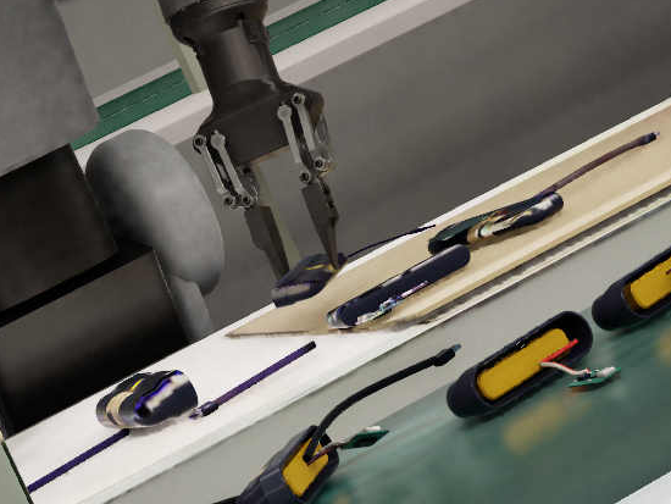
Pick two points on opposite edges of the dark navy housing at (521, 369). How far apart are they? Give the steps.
Actual size ≈ 2.8 cm
Edge pixels: (506, 345), (532, 388)
Size in pixels = √((532 - 506)² + (388 - 345)²) = 50 px
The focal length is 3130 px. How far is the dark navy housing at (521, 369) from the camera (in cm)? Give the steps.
Distance from the camera = focal length × actual size / size in pixels = 3130 × 2.8 / 50 = 175.3 cm
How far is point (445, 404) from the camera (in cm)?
184.6
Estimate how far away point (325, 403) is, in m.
1.875
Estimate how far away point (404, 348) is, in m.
1.897
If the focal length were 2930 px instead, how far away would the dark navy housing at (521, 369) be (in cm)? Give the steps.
Distance from the camera = focal length × actual size / size in pixels = 2930 × 2.8 / 50 = 164.1 cm
